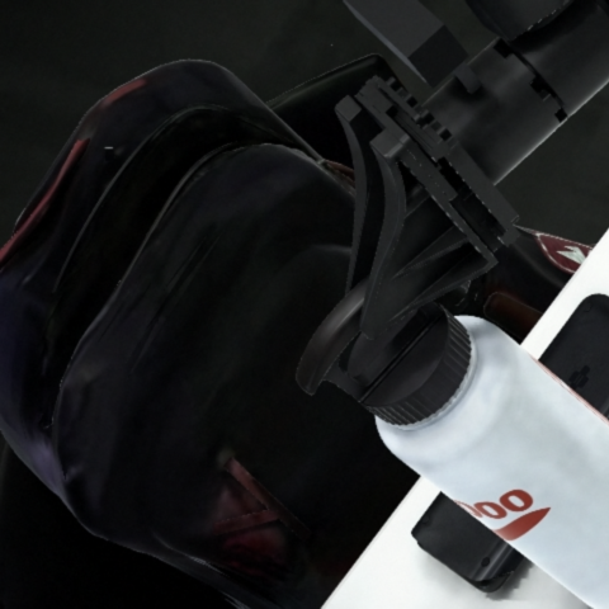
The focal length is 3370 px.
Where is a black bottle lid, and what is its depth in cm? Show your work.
Pixel: (437, 340)
Edges: (319, 326), (460, 384)
Apparent span = √((460 − 319)² + (384 − 326)²) = 152 px
Real span ≈ 8.2 cm
Depth = focal length × real span ÷ apparent span = 3370 × 8.2 ÷ 152 = 181.8 cm
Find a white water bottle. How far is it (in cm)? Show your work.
Pixel: (555, 482)
Edges: (498, 535), (596, 410)
Apparent span = √((596 − 498)² + (535 − 410)²) = 159 px
Real span ≈ 8.9 cm
Depth = focal length × real span ÷ apparent span = 3370 × 8.9 ÷ 159 = 188.6 cm
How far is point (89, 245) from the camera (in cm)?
211.8
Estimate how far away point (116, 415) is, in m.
2.080
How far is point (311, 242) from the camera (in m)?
2.131
